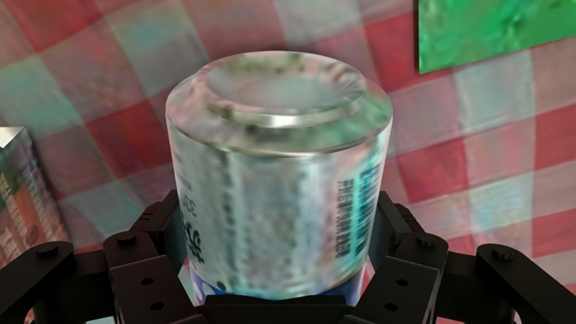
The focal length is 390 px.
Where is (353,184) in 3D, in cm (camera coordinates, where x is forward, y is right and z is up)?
(10.2, 1.7, -0.6)

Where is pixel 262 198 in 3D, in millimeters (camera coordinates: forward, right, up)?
(97, -6, -9)

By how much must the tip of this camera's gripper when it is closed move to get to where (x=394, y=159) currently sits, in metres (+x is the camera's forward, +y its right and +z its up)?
(0.024, 0.052, 0.021)

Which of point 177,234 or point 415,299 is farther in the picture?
point 177,234

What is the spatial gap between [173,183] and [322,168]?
108 mm

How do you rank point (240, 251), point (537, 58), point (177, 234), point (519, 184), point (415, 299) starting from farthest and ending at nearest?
1. point (519, 184)
2. point (537, 58)
3. point (177, 234)
4. point (240, 251)
5. point (415, 299)

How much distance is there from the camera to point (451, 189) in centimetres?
18.8

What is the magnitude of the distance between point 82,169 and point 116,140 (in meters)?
0.024

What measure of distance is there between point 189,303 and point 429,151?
0.134 m

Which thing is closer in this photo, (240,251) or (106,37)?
(240,251)

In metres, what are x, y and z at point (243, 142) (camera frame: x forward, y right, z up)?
(0.092, -0.010, 0.005)

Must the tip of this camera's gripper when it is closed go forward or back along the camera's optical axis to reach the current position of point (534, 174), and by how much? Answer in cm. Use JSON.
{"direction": "forward", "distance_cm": 3.0}

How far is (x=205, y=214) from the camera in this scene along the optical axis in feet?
0.353

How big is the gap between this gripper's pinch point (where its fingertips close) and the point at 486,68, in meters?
0.100

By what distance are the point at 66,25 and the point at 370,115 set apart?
4.56 inches

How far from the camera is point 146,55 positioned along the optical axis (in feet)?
0.491

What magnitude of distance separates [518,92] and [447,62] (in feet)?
0.121

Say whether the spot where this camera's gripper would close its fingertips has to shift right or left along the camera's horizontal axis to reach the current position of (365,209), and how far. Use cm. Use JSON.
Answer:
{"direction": "right", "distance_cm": 2.6}

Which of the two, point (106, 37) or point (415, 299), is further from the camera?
point (106, 37)

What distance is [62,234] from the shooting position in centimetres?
18.9

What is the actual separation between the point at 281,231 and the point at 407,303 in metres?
0.038

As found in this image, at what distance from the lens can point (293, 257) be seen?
0.108m

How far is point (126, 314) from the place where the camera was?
7.2 cm

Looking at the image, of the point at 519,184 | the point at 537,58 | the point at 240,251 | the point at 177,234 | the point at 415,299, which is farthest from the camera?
the point at 519,184

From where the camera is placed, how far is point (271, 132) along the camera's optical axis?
0.093m

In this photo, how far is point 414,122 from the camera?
0.168 metres

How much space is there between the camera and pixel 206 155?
0.095 meters
